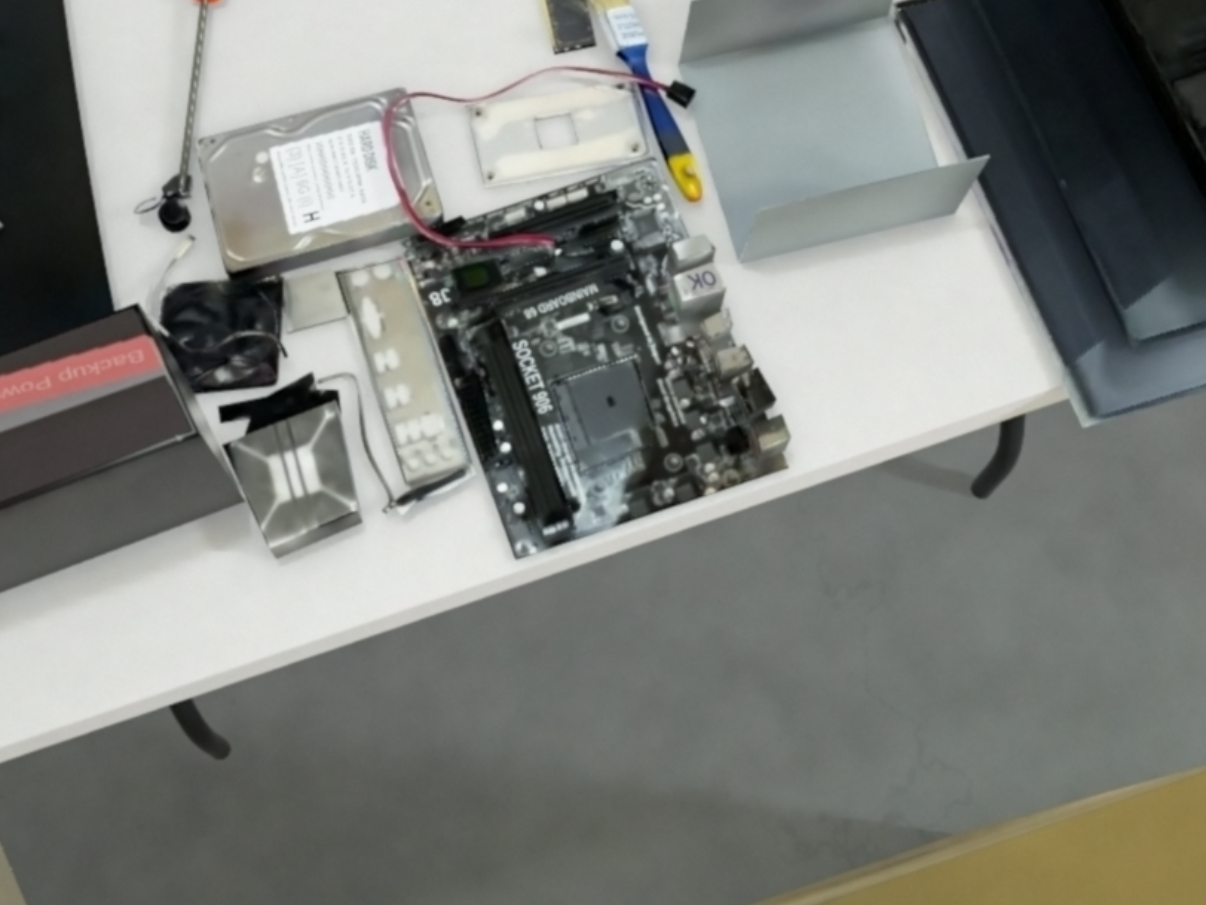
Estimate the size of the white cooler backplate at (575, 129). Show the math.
Actual span ≈ 11.4 cm
Edge pixels: (475, 147), (644, 118)
Span in the image = √((644 - 475)² + (147 - 118)²) = 171 px
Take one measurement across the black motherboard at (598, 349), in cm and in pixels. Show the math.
Actual span ≈ 22.8 cm
Edge pixels: (542, 193), (658, 512)
Span in the image = √((658 - 542)² + (512 - 193)²) = 339 px
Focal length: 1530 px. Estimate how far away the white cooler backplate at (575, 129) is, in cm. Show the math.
Depth = focal length × actual span / span in the image = 1530 × 11.4 / 171 = 102.0 cm
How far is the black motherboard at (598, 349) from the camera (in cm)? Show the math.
Depth = focal length × actual span / span in the image = 1530 × 22.8 / 339 = 102.9 cm
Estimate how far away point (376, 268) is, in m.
1.00
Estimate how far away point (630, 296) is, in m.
0.98
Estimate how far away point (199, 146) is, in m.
1.02
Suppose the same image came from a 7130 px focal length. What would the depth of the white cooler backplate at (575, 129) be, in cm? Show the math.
Depth = focal length × actual span / span in the image = 7130 × 11.4 / 171 = 475.3 cm
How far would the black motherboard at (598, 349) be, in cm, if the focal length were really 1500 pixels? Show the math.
Depth = focal length × actual span / span in the image = 1500 × 22.8 / 339 = 100.9 cm
